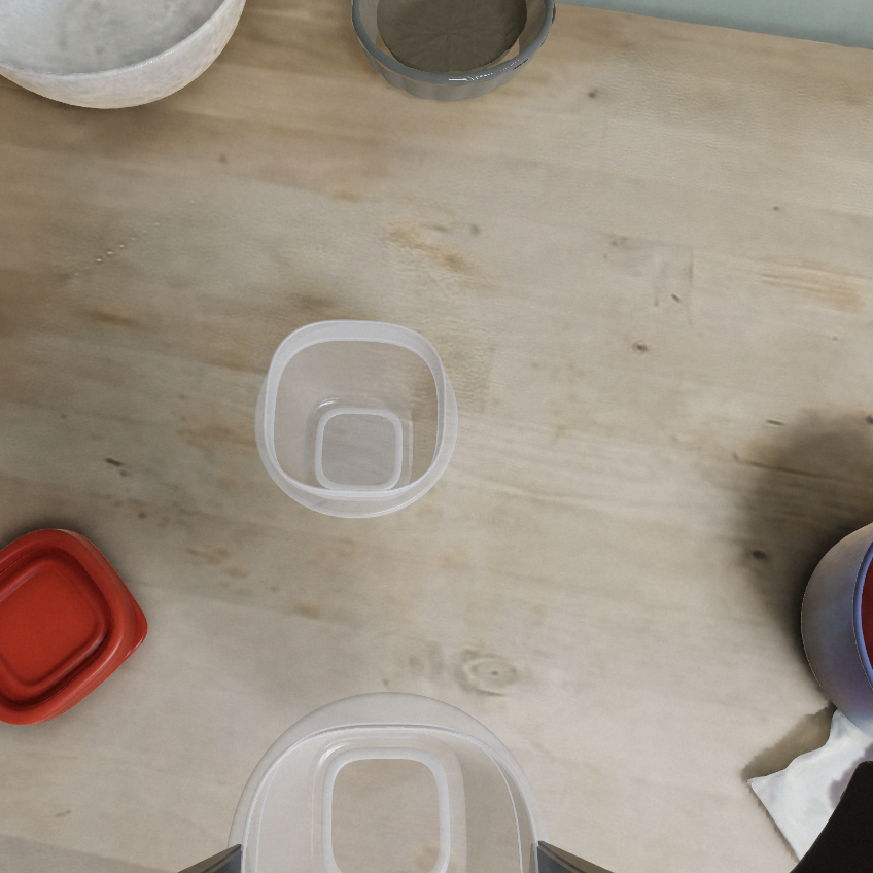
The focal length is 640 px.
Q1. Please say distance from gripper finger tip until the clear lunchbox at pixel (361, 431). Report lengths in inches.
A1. Around 6.8 inches

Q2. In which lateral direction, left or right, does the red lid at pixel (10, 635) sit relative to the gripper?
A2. Left

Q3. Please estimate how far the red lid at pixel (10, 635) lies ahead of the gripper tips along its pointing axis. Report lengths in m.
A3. Around 0.114 metres

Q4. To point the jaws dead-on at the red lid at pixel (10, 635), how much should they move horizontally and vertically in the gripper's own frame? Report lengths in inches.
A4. Left 5.9 inches, down 0.9 inches

